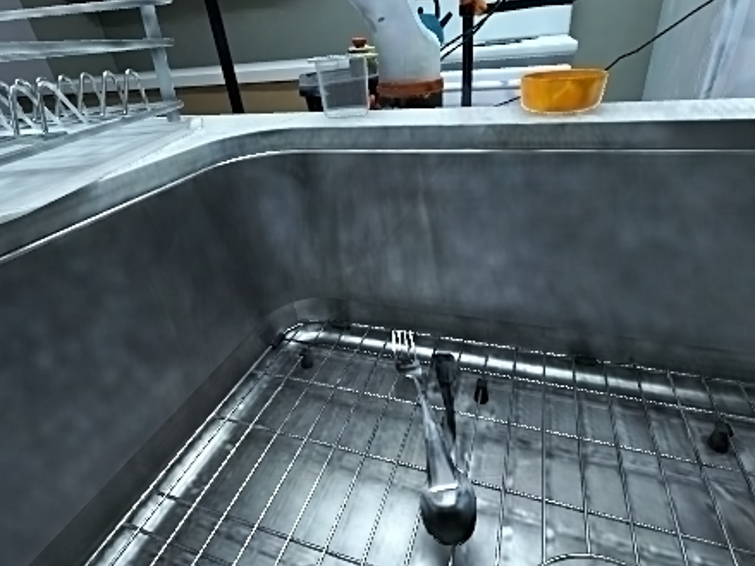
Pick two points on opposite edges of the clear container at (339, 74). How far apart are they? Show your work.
Physical span ≈ 5.8 cm
Edge pixels: (342, 55), (348, 116)
Span in pixels = √((348 - 342)² + (116 - 55)²) = 61 px
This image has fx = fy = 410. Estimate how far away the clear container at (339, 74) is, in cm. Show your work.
Depth = focal length × physical span / span in pixels = 410 × 5.8 / 61 = 39.0 cm
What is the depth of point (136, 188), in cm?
32.1
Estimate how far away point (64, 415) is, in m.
0.27
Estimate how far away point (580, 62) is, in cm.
177.2
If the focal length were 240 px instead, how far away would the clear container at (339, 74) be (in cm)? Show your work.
Depth = focal length × physical span / span in pixels = 240 × 5.8 / 61 = 22.8 cm
